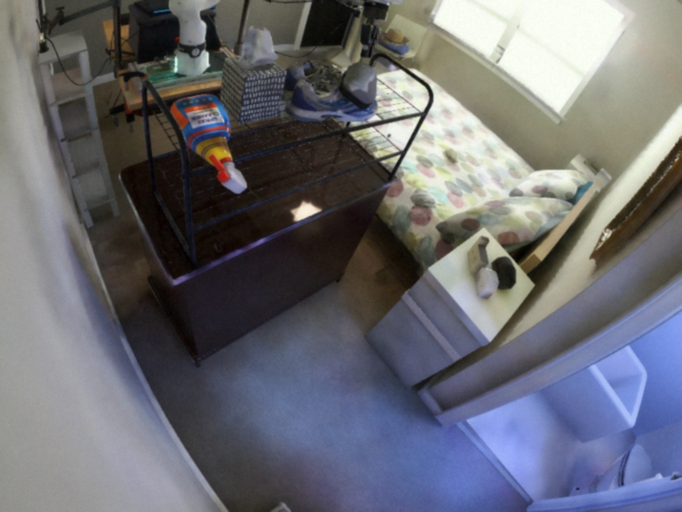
**Question:** Guess how far point (x=273, y=276) is from the lens. Answer in centimeters. Round it.
**Answer:** About 126 cm

**Question:** Estimate the distance from the camera to point (x=299, y=270). Answer in centimeters. Round it.
**Answer:** About 140 cm

**Question:** What's the depth of point (x=282, y=114) in this frame? Answer in centimeters. Round it.
**Answer:** About 235 cm

